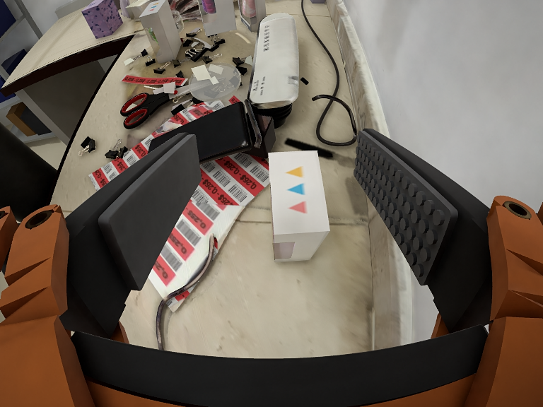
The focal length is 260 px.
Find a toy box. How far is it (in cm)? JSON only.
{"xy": [298, 220], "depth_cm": 21.1}
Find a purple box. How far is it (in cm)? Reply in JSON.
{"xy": [107, 22], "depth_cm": 57.1}
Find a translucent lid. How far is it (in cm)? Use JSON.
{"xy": [221, 73], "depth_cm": 45.8}
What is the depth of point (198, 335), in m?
0.299
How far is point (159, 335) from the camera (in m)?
0.290
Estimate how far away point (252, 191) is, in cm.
37.1
